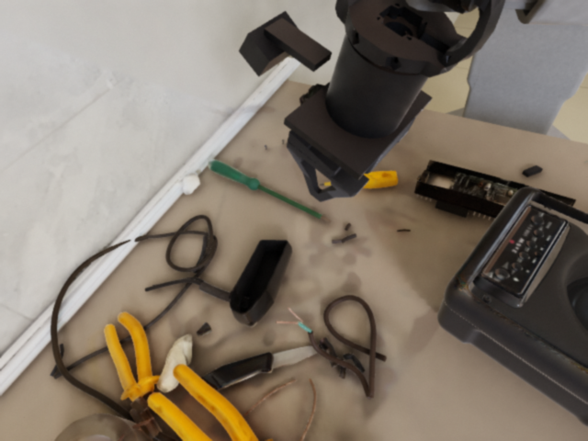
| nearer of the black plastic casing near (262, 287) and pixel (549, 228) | Pixel (549, 228). |
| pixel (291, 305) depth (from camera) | 42.1 centimetres. |
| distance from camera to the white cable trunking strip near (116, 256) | 49.7 centimetres. |
